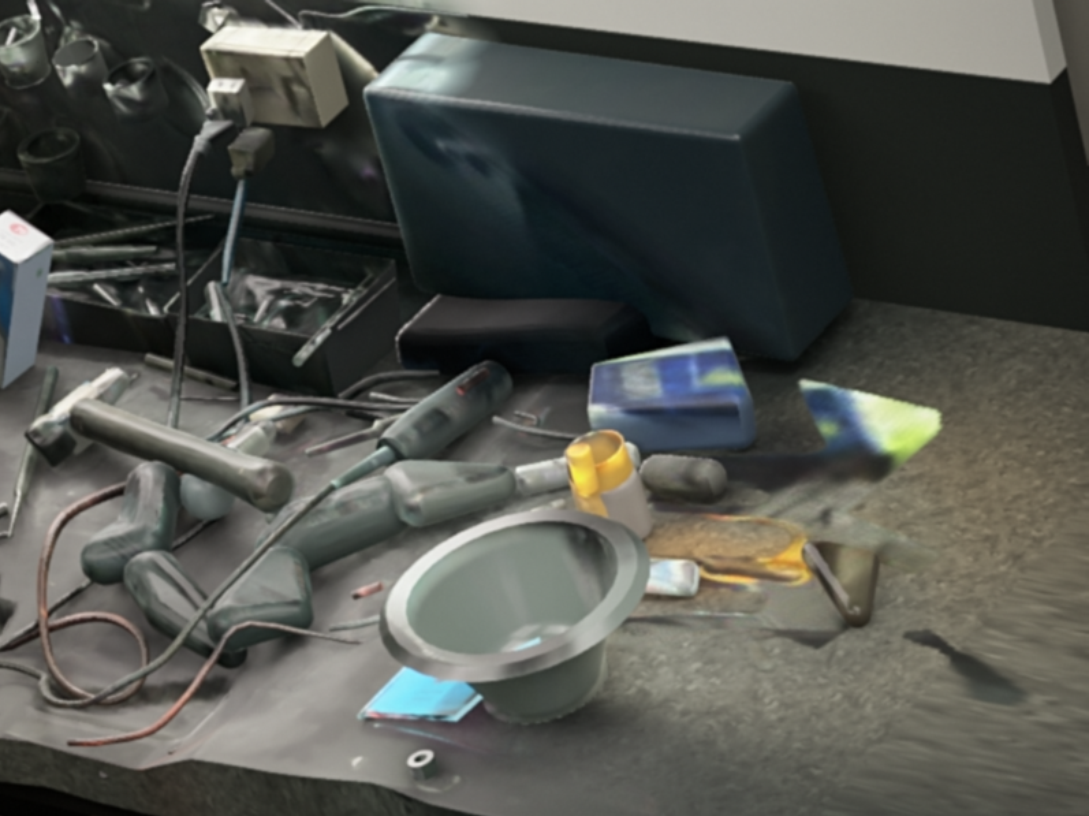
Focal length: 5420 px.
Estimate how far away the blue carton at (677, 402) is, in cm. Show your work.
Actual size ≈ 13.3 cm
Endpoints: (590, 420), (748, 389)
Apparent size = sqrt((748 - 590)^2 + (420 - 389)^2) = 161 px
Distance from the camera = focal length * actual size / apparent size = 5420 * 13.3 / 161 = 447.7 cm
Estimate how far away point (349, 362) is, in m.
4.57
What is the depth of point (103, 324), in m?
4.73
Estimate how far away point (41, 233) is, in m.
4.67
